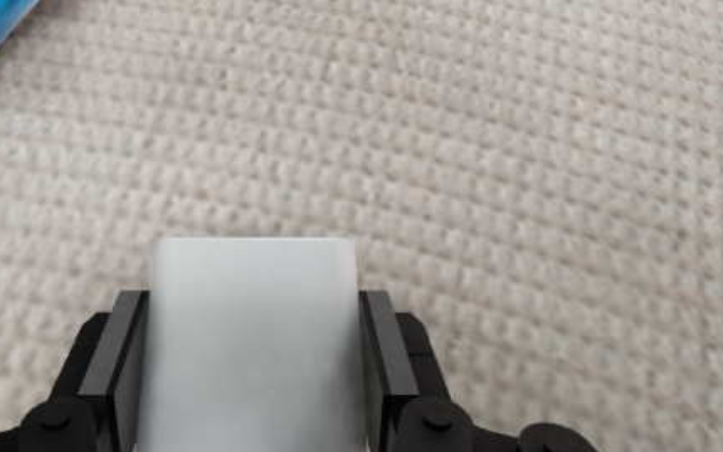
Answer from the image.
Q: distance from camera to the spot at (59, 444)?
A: 10 centimeters.
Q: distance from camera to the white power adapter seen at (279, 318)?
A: 14 centimeters.
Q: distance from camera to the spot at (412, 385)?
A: 12 centimeters.
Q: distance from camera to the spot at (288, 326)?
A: 14 centimeters.
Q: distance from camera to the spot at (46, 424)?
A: 10 centimeters.
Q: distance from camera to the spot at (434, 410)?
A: 11 centimeters.
